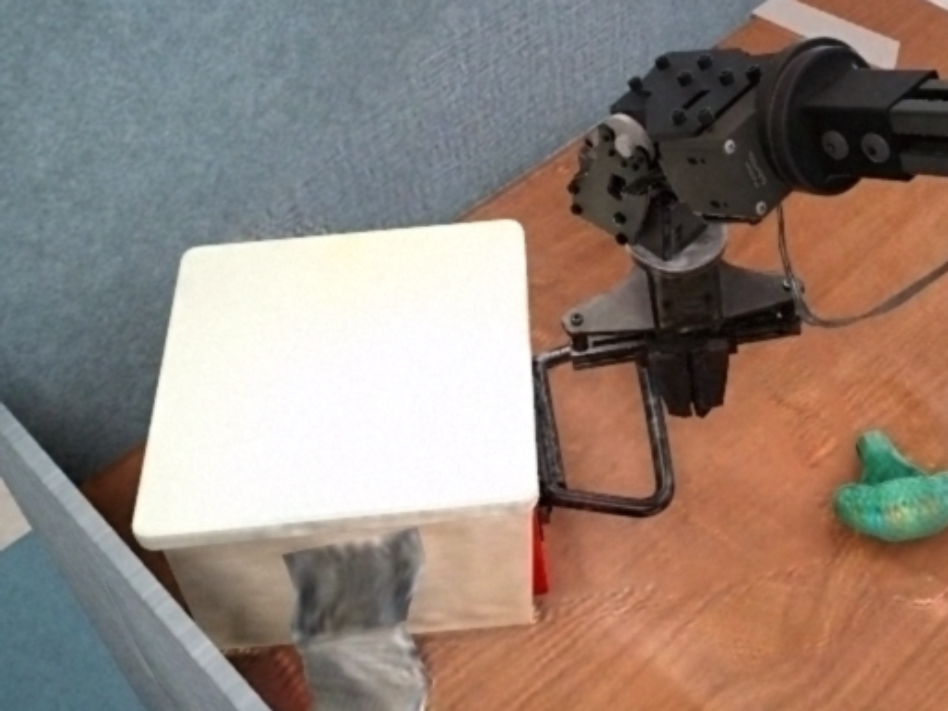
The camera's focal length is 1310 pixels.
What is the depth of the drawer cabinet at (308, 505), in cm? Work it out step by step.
Actual span ≈ 15.0 cm
Endpoints: (134, 515), (539, 493)
Span in the image = sqrt((539 - 134)^2 + (515 - 493)^2) = 406 px
Depth = focal length * actual span / span in the image = 1310 * 15.0 / 406 = 48.4 cm
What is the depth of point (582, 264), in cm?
69.5
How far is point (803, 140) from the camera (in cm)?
38.1
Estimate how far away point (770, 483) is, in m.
0.599
